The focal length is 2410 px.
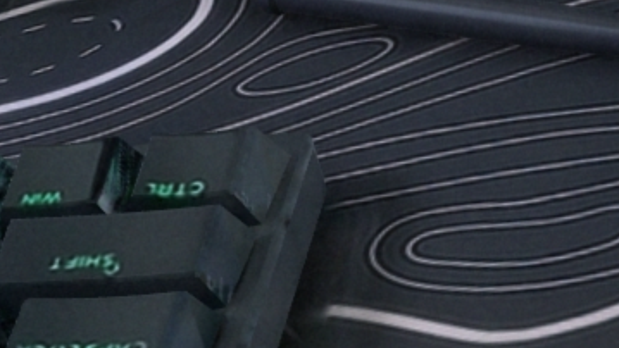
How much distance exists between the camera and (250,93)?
445 mm

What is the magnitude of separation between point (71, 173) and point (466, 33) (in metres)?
0.08

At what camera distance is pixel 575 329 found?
0.38 m

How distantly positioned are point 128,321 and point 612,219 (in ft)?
0.27

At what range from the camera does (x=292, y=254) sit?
15.35 inches

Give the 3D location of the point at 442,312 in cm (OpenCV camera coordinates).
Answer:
(2.1, 2.2, 38.7)

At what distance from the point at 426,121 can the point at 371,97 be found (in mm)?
14

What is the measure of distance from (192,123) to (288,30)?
2.8 cm

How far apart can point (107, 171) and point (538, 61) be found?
8.2 cm

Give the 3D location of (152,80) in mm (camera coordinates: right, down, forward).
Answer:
(-30, -18, 456)

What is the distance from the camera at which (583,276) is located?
0.38 metres

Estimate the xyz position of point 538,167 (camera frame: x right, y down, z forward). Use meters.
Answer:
(0.038, -0.001, 0.407)

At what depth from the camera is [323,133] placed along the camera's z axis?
43.0 centimetres

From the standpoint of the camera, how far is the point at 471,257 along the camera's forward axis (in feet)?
1.29

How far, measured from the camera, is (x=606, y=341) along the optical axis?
0.37 meters

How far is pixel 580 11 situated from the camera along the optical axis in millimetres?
422

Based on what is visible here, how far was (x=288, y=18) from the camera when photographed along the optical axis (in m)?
0.46

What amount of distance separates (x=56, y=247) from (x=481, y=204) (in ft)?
0.24
